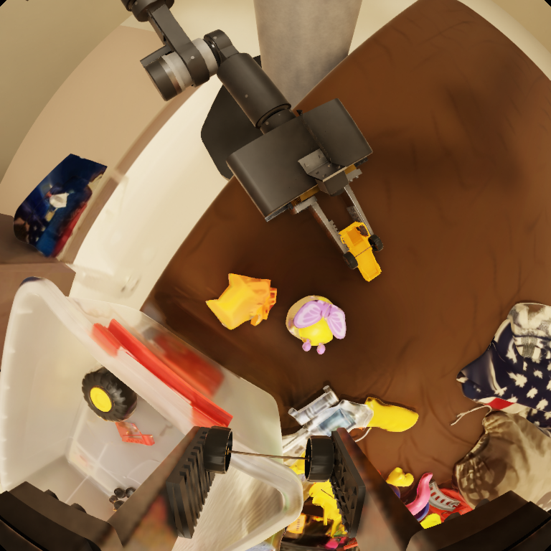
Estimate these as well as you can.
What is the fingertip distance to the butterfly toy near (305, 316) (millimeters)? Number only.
190
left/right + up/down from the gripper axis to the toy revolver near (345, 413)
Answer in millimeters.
88 right and 74 down
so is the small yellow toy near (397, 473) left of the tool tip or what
no
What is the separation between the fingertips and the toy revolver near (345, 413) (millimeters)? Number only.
240
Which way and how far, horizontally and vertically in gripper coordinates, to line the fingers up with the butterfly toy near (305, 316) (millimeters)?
33 right and 50 up
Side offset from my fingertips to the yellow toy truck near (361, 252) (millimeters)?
98 right
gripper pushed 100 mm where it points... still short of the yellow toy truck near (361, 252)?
yes
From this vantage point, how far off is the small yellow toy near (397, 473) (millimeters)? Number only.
292
